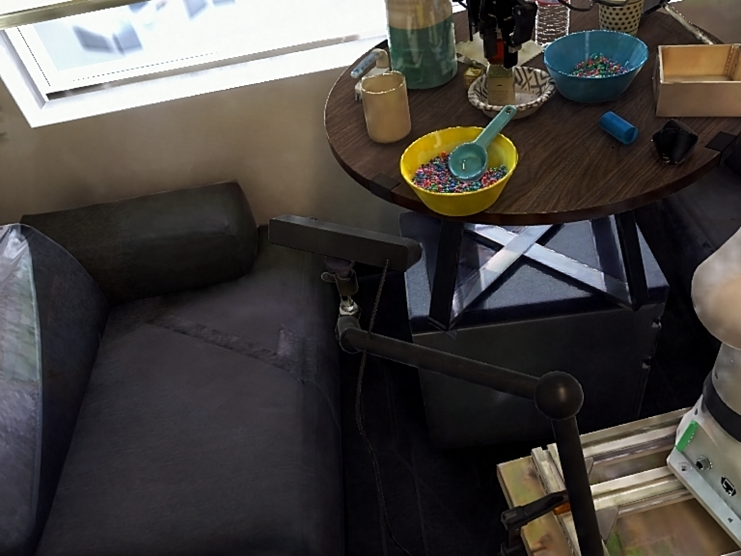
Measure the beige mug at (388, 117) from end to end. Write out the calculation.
Actual size ~ 12.1 cm
Opposite edges: (380, 74), (393, 142)
Apparent size = sqrt((393 - 380)**2 + (142 - 74)**2) = 69 px
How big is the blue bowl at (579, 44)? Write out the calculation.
Actual size ~ 15.6 cm
Opposite edges: (546, 66), (642, 66)
Apparent size = 642 - 546 = 96 px
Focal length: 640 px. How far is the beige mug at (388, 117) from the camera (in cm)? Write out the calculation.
Depth = focal length * actual size / apparent size = 640 * 12.1 / 69 = 112.2 cm
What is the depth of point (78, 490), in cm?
151.3
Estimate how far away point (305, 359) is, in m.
1.743
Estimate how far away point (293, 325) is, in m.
1.791
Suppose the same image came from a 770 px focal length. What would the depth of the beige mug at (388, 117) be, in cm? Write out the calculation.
Depth = focal length * actual size / apparent size = 770 * 12.1 / 69 = 135.0 cm
